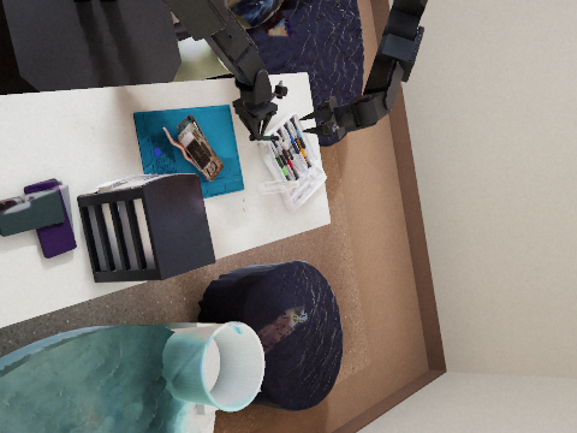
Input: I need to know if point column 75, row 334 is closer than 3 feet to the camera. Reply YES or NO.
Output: NO
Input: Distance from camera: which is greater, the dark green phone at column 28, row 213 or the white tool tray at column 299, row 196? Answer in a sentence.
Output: The white tool tray is further.
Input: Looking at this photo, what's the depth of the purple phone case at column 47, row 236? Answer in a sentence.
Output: Its depth is about 5.4 feet.
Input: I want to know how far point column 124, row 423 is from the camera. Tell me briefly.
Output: About 7.9 feet from the camera.
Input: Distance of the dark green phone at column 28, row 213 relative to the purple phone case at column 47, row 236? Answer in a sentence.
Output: I get 0.2 feet.
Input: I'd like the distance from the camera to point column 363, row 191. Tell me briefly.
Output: 12.5 feet or so.
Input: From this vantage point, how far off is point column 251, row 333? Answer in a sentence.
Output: Its depth is about 8.5 feet.
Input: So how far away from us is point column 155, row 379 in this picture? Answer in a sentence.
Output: Point column 155, row 379 sits about 8.3 feet away.
